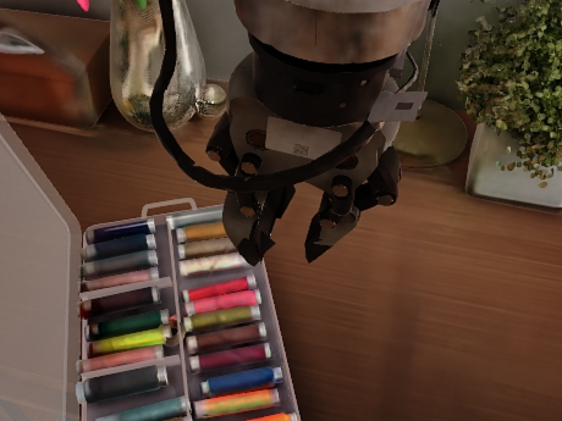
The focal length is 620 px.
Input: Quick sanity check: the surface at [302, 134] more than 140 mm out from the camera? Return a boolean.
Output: True
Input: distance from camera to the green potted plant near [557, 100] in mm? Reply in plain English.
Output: It's roughly 498 mm from the lens.
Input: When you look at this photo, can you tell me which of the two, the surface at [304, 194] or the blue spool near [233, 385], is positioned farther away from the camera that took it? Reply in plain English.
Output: Farther: the surface at [304, 194]
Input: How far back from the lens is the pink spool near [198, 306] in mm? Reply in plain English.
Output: The camera is 502 mm from the pink spool near [198, 306].
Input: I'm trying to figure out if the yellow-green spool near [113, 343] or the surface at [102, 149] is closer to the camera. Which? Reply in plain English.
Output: Looks like the yellow-green spool near [113, 343].
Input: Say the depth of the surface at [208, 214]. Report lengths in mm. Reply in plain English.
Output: The depth is 564 mm.
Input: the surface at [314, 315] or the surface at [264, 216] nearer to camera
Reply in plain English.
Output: It's the surface at [264, 216].
